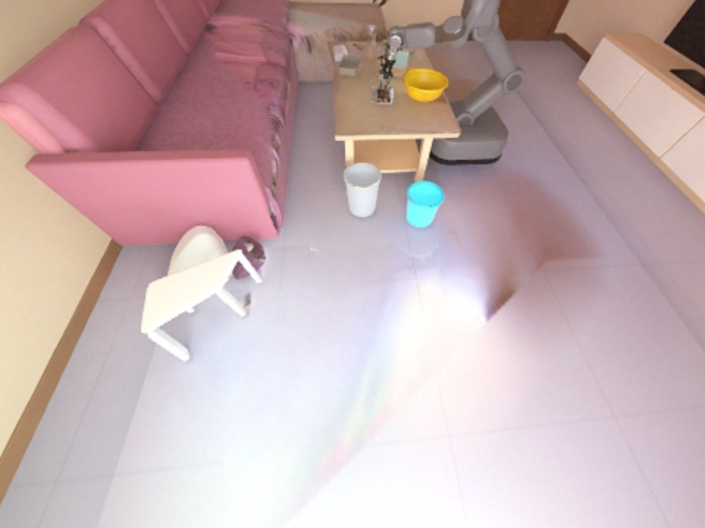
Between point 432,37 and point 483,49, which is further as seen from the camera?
point 483,49

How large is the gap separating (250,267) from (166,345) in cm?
49.0

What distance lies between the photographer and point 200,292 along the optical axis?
1.277 m

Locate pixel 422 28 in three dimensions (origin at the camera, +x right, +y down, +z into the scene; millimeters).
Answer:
(365, -1229, 1414)

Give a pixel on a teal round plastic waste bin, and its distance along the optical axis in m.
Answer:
(425, 200), 1.890 m

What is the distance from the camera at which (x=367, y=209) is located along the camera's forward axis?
185.8 centimetres

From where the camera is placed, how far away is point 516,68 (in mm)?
1749

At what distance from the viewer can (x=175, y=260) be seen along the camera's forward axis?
1.612m

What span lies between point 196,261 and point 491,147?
2123 mm

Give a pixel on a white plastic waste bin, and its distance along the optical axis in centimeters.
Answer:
[359,188], 167.1 centimeters

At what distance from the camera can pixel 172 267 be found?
1.620 meters

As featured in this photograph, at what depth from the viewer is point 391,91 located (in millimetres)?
1840

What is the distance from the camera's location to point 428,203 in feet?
6.213

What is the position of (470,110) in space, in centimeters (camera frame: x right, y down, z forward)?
(87.4, -113.3, 197.5)

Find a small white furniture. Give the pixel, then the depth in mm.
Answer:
[190, 286], 1295 mm

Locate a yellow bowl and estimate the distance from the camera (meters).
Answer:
[428, 78], 1.828 meters

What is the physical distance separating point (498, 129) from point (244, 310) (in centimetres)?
216.6

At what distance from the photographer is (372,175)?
1.831m

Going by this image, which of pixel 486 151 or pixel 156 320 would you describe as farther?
pixel 486 151

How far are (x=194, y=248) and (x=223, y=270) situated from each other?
375 mm

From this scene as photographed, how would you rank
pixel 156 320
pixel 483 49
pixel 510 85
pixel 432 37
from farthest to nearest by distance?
pixel 510 85 > pixel 483 49 > pixel 432 37 > pixel 156 320
